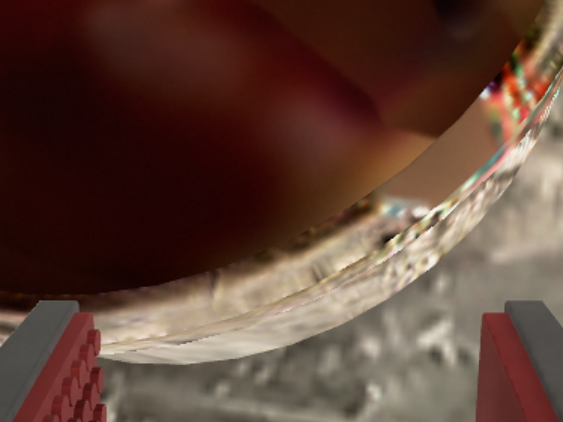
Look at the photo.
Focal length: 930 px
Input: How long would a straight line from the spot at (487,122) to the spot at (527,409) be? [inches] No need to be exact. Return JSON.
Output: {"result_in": 3}
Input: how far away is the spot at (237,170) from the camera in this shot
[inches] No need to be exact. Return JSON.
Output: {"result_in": 7}
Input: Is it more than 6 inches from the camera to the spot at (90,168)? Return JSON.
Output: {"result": true}
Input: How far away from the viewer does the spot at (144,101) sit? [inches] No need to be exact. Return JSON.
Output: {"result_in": 8}
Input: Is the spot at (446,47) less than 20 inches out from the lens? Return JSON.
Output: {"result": true}
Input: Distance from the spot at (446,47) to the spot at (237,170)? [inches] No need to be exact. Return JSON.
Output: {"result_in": 2}
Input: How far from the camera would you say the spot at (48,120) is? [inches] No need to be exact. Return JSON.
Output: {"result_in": 8}
